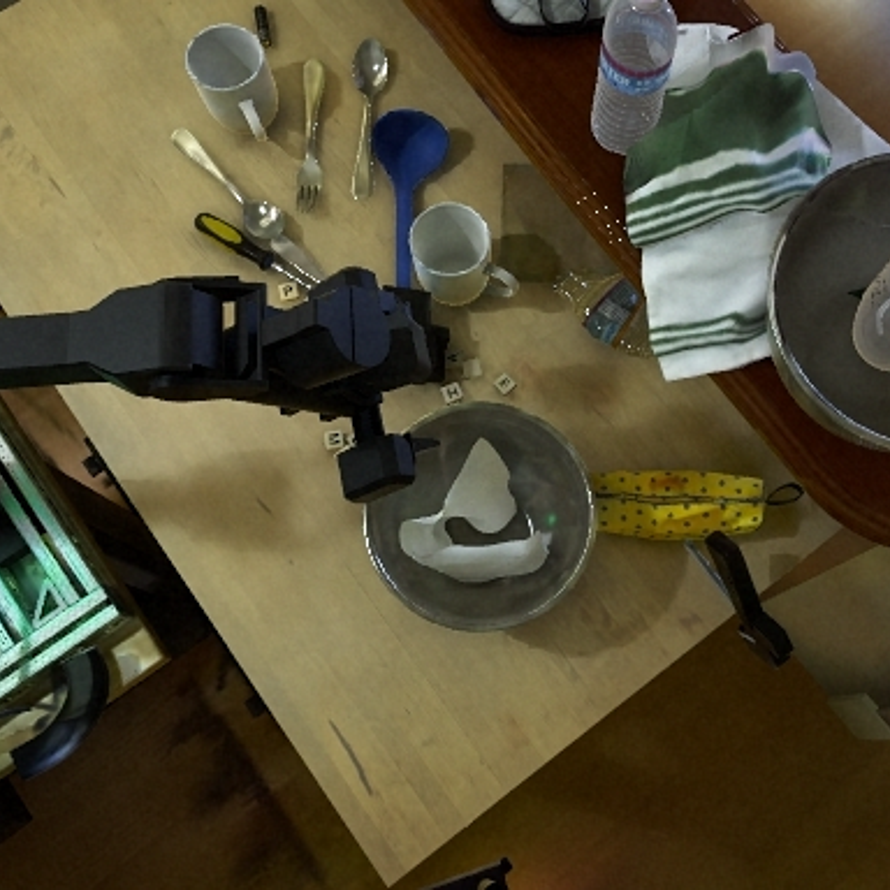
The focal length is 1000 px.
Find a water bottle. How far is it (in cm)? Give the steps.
Position in the image: (645, 79)
Opposite edges: (598, 71), (667, 80)
Apparent span = √((667 − 598)² + (80 − 71)²) = 70 px
Real span ≈ 6.1 cm
Depth = focal length × real span / apparent span = 1000 × 6.1 / 70 = 87.1 cm
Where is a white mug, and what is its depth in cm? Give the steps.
Position in the image: (455, 281)
Opposite edges: (429, 207), (476, 296)
Apparent span = √((476 − 429)² + (296 − 207)²) = 101 px
Real span ≈ 10.4 cm
Depth = focal length × real span / apparent span = 1000 × 10.4 / 101 = 103.0 cm
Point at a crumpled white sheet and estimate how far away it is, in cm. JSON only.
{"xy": [494, 499], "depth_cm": 99.8}
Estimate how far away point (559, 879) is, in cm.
181.0
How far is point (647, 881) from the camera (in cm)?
181.5
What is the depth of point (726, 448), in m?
1.074
